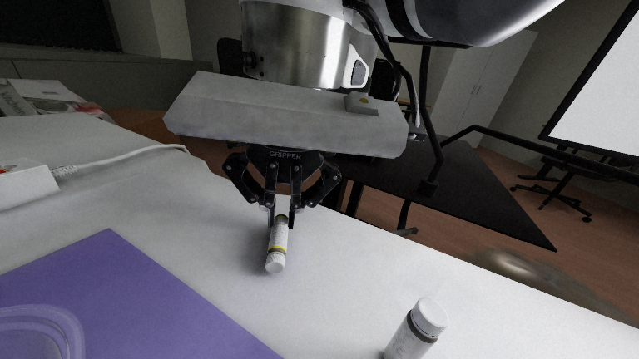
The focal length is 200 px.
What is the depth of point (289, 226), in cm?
26.9
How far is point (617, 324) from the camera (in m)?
0.239
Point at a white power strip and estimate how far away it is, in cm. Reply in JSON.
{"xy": [14, 191], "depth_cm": 24.8}
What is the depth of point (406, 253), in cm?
28.9
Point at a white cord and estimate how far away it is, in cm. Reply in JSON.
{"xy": [120, 158], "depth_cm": 36.0}
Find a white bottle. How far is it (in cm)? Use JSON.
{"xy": [279, 220], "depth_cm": 26.7}
